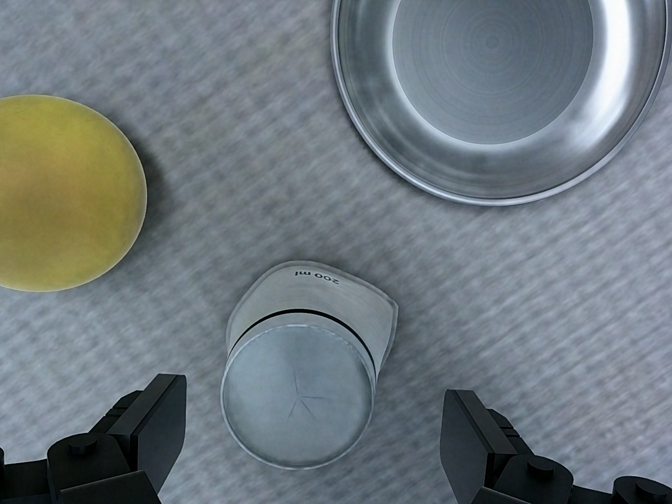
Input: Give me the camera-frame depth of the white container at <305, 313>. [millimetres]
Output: It's roughly 175 mm from the lens.
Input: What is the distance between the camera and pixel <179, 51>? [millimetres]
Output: About 223 mm.
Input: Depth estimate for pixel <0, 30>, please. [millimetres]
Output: About 221 mm.
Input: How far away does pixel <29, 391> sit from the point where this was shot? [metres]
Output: Close to 0.244 m.
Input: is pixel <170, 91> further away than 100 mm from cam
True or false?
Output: True.
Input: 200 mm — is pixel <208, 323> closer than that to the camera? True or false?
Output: False.
